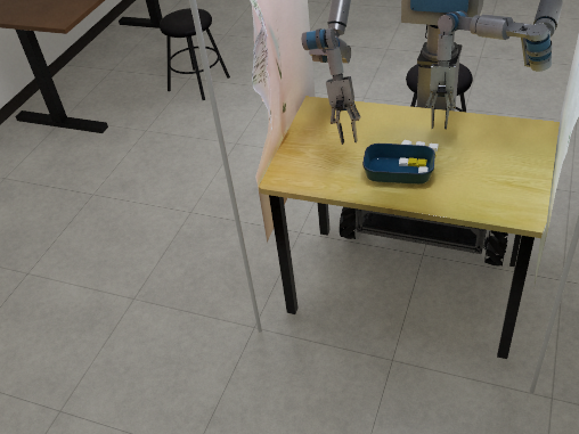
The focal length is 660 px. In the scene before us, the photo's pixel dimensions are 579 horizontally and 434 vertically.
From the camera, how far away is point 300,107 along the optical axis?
271.2cm

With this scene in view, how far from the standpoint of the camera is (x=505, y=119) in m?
2.523

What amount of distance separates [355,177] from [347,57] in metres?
0.467

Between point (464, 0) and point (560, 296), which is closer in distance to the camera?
point (560, 296)

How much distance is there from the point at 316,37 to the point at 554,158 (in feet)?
3.070

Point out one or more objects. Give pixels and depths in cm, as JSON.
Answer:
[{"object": "blue plastic storage bin", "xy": [380, 169], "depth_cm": 237.3}]

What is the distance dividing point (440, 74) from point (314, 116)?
1.841 feet

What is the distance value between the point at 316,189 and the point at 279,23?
2.009 ft

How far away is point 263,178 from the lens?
2402 millimetres

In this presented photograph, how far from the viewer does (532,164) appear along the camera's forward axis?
2.317 metres

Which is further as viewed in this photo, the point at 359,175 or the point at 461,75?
the point at 461,75

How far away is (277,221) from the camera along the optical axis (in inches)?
98.38

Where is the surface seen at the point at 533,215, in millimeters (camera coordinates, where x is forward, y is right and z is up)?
(2134, 784, 4)

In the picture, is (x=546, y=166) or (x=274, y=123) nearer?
(x=546, y=166)

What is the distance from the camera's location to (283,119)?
256.3 centimetres

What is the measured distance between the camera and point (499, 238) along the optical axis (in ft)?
9.297

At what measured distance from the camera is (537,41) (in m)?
2.061

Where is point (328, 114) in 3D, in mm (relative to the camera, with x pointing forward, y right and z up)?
(2657, 158, 411)
